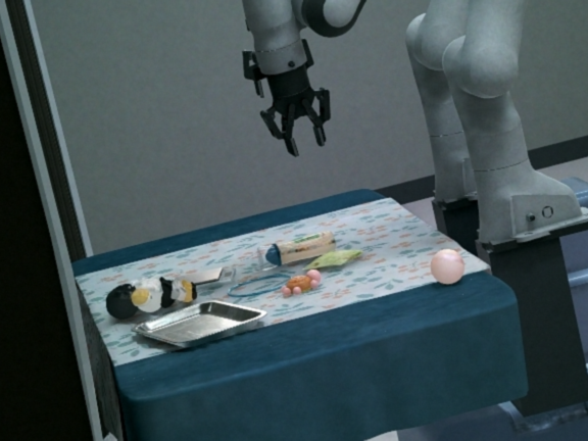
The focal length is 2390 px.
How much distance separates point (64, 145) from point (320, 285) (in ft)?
5.236

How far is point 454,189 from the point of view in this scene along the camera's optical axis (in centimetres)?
504.2

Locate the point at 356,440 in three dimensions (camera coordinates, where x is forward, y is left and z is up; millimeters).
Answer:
(4114, -108, -378)

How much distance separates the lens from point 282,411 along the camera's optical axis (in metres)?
4.085

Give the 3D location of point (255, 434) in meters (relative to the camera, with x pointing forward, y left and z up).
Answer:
(4.080, 0.065, -0.365)

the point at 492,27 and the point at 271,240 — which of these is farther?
the point at 271,240

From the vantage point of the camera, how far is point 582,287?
4.792m

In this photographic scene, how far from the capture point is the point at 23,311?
3980 mm

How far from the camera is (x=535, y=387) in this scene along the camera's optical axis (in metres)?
4.600

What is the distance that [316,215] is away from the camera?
528.1 cm

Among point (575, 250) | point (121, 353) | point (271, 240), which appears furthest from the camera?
point (271, 240)

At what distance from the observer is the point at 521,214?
454.3 centimetres

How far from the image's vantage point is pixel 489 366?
4.133 meters

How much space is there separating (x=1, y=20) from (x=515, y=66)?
3.493ft

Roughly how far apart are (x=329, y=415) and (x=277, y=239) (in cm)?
105.8

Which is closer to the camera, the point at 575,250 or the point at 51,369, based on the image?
the point at 51,369

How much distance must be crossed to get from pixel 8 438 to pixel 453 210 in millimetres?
1357
